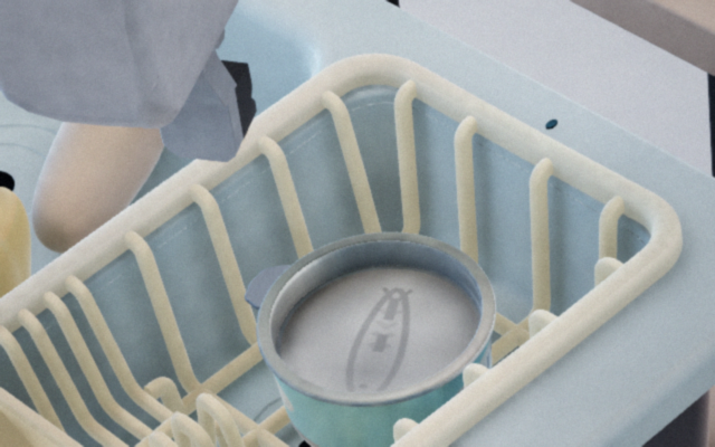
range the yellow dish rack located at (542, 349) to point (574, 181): 7 cm
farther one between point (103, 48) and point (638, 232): point (638, 232)
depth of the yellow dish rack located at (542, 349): 63 cm
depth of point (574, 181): 68 cm
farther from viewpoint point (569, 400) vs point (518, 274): point (518, 274)
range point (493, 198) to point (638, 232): 6 cm
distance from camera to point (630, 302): 64 cm
